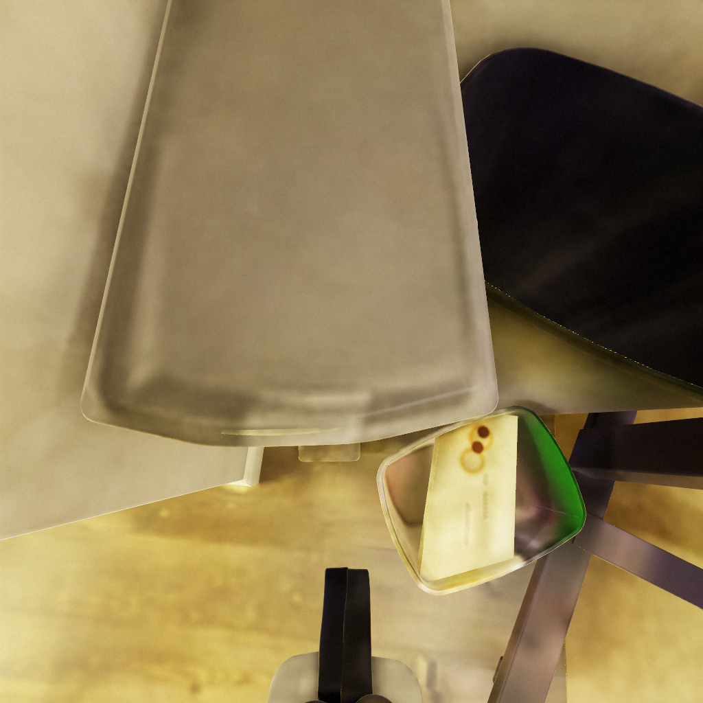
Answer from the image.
- To line the hand up with pixel (217, 239), how far left or right, and how far up or down? Give it in inches. Tell me briefly.
- 3.1 inches to the left and 4.6 inches up should do it.
- Is pixel (277, 255) further left than the gripper is?
- yep
- In the photo, does pixel (131, 219) appear to the left of the hand?
- yep
- How far does the TCP still need to travel forward to reach the level of pixel (277, 255)? Give it in inches. Tell me briefly.
- Close to 5.2 inches.
